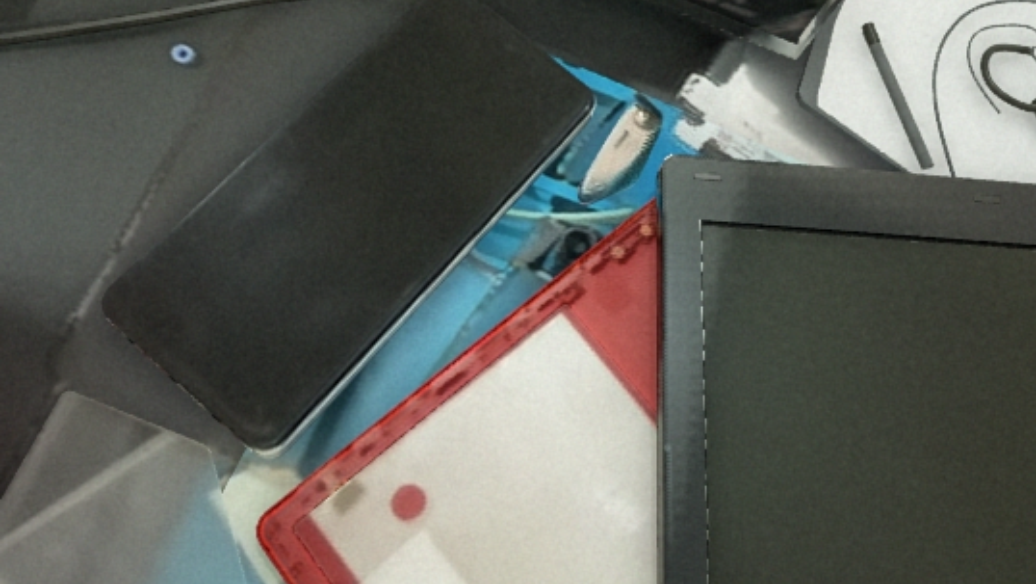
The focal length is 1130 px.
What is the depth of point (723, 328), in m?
0.37
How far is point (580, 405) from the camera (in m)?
0.37
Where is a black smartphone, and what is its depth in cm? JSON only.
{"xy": [295, 270], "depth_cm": 36.6}
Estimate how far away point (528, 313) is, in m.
0.38
